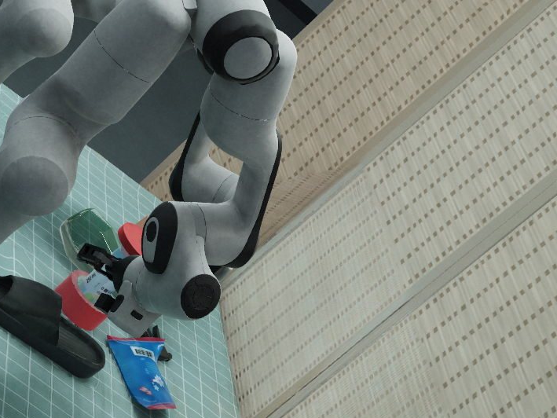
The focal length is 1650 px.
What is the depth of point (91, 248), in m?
2.66
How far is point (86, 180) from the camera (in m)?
3.35
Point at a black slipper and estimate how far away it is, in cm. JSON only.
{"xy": [81, 357], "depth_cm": 274.2}
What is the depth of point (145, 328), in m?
2.60
